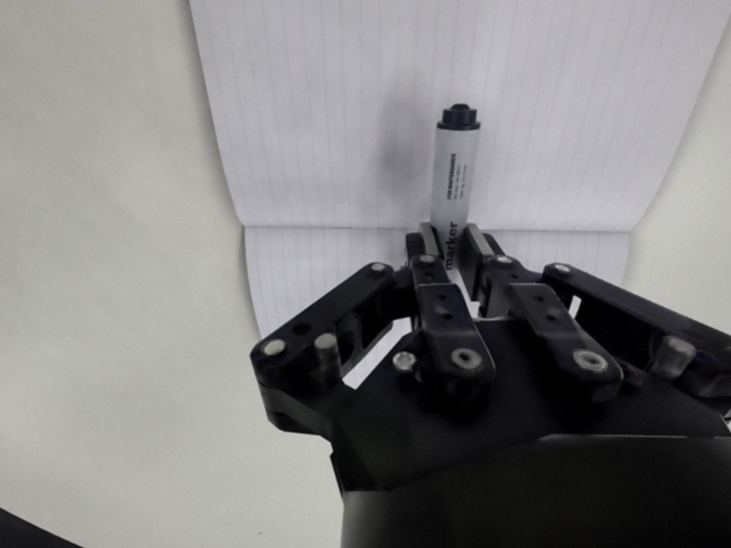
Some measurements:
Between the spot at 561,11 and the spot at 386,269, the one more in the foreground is the spot at 386,269.
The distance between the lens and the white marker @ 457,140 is 0.130 metres.
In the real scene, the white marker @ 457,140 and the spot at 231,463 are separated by 0.355 metres, point to point.
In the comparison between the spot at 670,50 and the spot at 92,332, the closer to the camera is the spot at 670,50.
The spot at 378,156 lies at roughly 0.168 metres from the camera.
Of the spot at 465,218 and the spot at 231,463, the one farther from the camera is the spot at 231,463.
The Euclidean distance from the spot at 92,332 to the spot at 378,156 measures 0.247 metres.
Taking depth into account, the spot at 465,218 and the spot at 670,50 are 0.113 metres apart.
